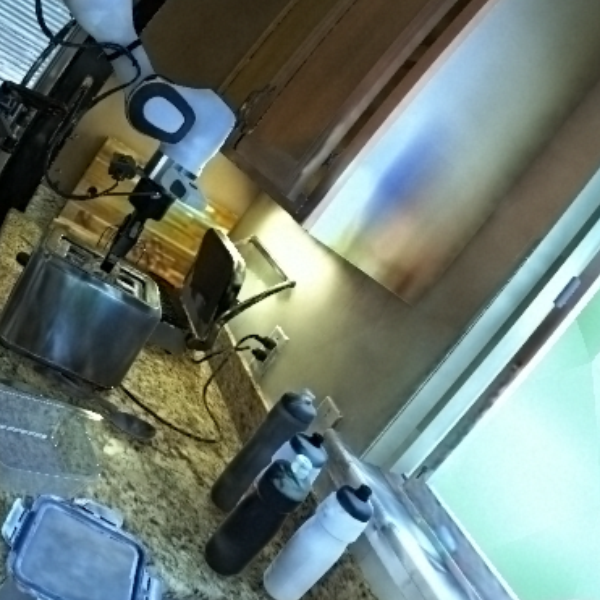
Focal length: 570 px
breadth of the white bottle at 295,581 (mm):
74
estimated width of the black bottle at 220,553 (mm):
72
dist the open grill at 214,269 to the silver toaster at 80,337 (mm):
531
